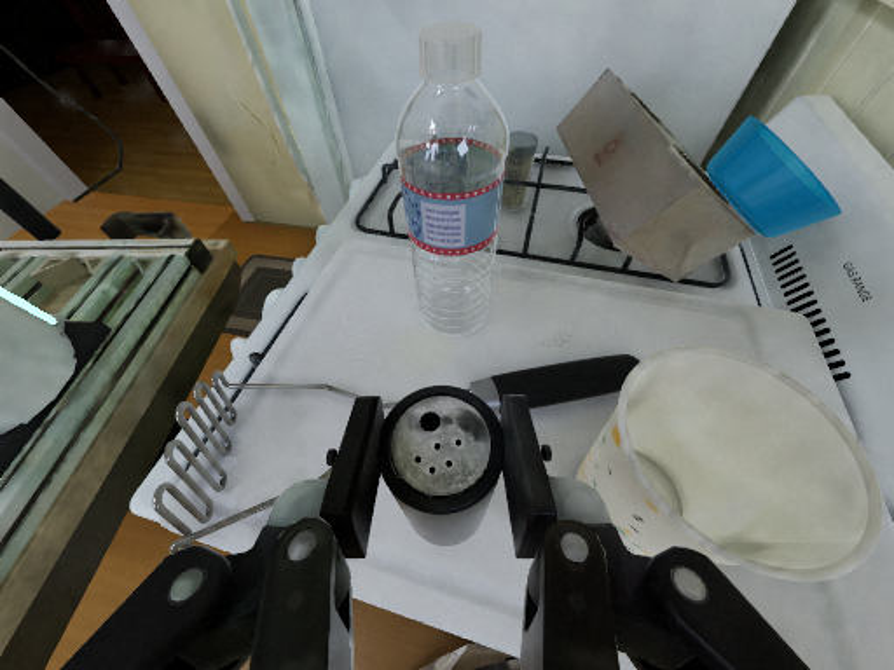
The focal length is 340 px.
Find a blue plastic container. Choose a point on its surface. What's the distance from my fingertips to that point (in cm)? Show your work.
Where the fingertips would meet: pixel (441, 413), depth ≈ 11.0 cm
Blue plastic container: pixel (769, 189), depth ≈ 29.4 cm
Forward = object depth - fingertip depth = 29.4 - 11.0 = 18.4 cm
Right of the fingertips ≈ 27.7 cm
Down from the fingertips ≈ -15.0 cm
Straight-line distance = sqrt(forward^2 + right^2 + down^2) = sqrt(18.4^2 + 27.7^2 + (-15.0)^2) = 36.5 cm
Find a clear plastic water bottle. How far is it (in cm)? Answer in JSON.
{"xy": [428, 150], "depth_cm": 16.8}
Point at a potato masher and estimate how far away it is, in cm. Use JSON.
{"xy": [206, 501], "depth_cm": 20.8}
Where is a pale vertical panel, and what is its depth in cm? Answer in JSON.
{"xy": [304, 121], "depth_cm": 63.8}
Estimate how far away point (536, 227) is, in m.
0.484
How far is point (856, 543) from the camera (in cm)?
11.2
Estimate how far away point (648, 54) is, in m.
0.465
